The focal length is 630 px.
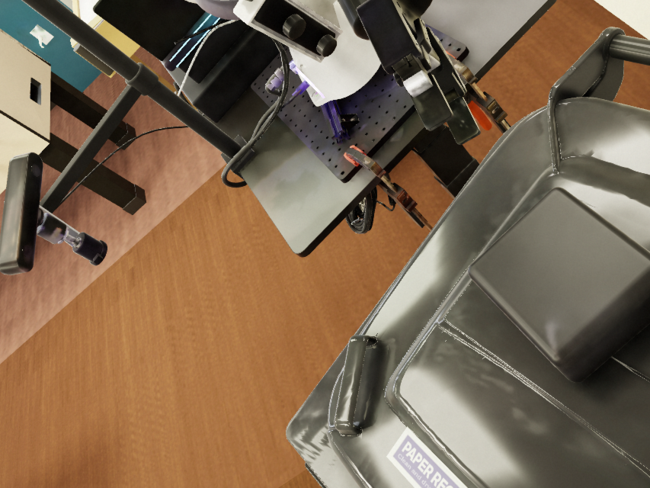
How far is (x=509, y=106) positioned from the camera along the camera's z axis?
2.018 m

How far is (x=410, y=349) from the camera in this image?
1.927ft

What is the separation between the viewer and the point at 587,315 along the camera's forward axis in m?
0.429

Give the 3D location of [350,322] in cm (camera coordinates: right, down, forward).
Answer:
(8.3, 24.9, 201.9)

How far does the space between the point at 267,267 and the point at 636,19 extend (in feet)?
4.796

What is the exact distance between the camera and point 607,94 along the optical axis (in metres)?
0.652

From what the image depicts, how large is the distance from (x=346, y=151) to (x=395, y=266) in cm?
98.1

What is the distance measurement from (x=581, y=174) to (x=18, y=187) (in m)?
0.690

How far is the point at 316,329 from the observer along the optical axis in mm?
2095

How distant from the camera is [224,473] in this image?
205.8 centimetres

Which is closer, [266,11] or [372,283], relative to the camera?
[266,11]

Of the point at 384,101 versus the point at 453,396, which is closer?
the point at 453,396

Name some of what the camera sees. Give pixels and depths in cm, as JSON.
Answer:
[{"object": "clamp", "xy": [418, 219], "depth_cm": 114.5}, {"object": "dark rectangular box", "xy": [554, 268], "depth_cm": 45.9}]

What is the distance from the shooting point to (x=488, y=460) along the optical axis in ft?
1.584

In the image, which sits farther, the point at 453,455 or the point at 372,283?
the point at 372,283

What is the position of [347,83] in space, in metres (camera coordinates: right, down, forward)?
(0.039, -0.275, 1.085)

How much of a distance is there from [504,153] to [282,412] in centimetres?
156.2

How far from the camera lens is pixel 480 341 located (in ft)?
1.722
